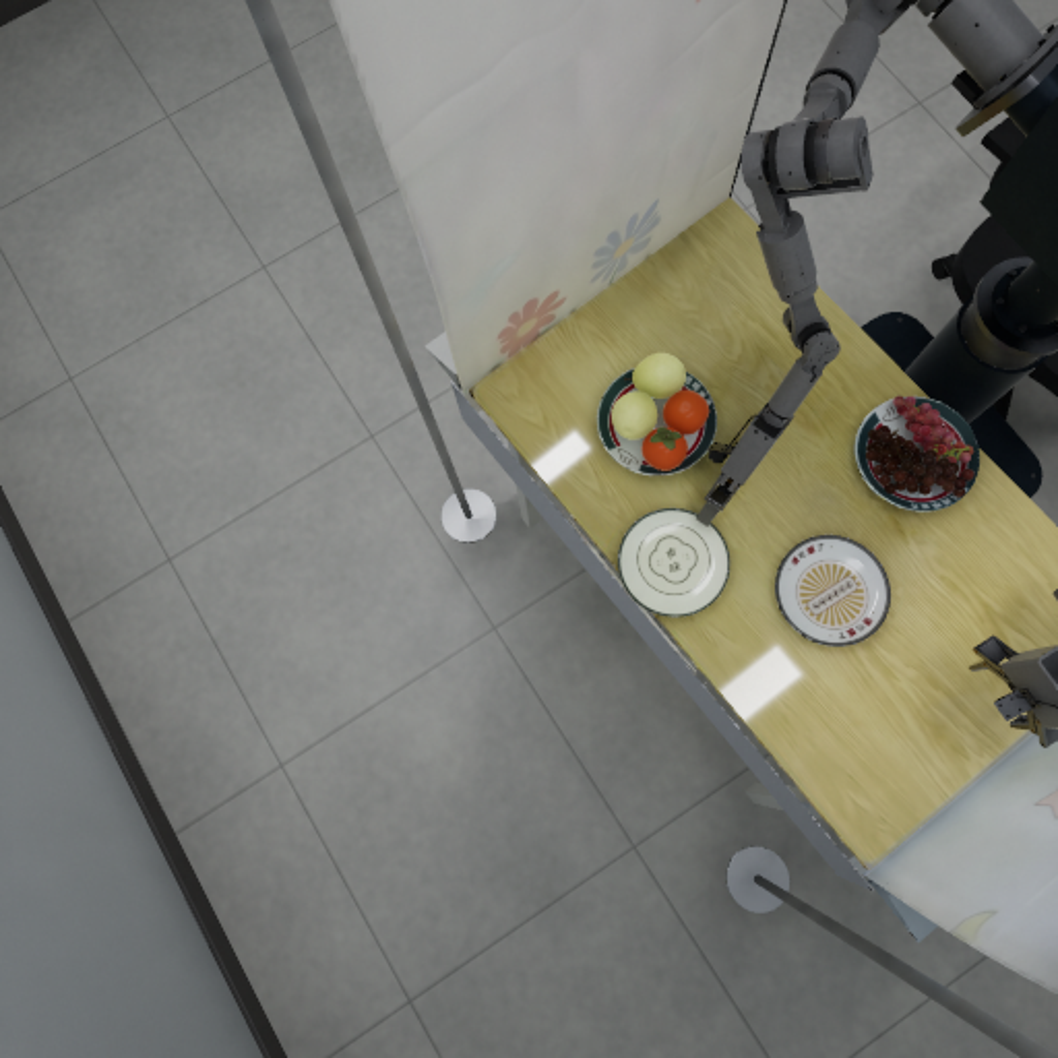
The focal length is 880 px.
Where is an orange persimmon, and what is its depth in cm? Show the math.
Pixel: (658, 453)
Edges: (649, 433), (679, 463)
Size in the image = sqrt((679 - 649)^2 + (463 - 433)^2) = 42 px
Real size: about 7.0 cm
Depth = focal length * real size / size in the image = 880 * 7.0 / 42 = 146.7 cm
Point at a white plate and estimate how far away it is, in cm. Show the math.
Pixel: (676, 579)
Edges: (618, 563), (729, 563)
Size in the image = 729 - 618 = 111 px
Real size: about 17.7 cm
Depth = focal length * real size / size in the image = 880 * 17.7 / 111 = 140.3 cm
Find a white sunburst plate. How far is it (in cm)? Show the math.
Pixel: (842, 587)
Edges: (775, 590), (890, 590)
Size in the image = 890 - 775 = 115 px
Real size: about 17.9 cm
Depth = focal length * real size / size in the image = 880 * 17.9 / 115 = 137.0 cm
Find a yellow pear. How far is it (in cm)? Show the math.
Pixel: (627, 408)
Edges: (617, 431), (650, 399)
Size in the image = sqrt((650 - 617)^2 + (431 - 399)^2) = 46 px
Real size: about 7.4 cm
Depth = focal length * real size / size in the image = 880 * 7.4 / 46 = 141.6 cm
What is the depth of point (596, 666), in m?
2.12
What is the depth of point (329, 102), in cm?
256.6
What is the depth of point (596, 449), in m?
1.48
